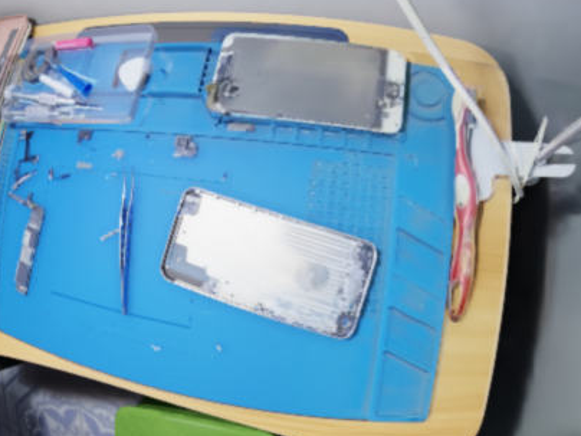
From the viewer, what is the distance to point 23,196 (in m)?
0.303

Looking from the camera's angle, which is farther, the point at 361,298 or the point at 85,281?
the point at 85,281

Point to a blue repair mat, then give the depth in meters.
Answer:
(384,344), 0.261 meters

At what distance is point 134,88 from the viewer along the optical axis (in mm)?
288

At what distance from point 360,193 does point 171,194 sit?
0.151 metres

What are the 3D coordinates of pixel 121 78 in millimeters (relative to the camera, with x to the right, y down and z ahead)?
(-154, -122, 289)

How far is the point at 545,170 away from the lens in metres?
0.248

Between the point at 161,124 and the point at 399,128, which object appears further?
the point at 161,124

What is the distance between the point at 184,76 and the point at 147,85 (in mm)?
37

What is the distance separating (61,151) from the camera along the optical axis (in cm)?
30.3

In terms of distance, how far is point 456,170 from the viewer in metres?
0.257

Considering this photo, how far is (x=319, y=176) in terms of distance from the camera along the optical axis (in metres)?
0.280

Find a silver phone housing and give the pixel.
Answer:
[296, 287]

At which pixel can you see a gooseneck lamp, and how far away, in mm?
(573, 131), 182 mm

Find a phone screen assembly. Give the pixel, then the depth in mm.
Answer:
(242, 87), 276 mm

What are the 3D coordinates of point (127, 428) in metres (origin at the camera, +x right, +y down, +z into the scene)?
(-0.283, 0.355, 0.512)

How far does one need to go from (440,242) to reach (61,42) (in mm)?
403

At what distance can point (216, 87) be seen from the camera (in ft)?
0.894

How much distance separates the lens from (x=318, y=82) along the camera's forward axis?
0.271m

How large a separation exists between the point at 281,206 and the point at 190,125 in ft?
0.338

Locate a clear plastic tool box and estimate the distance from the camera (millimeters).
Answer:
[127, 41], 296 millimeters
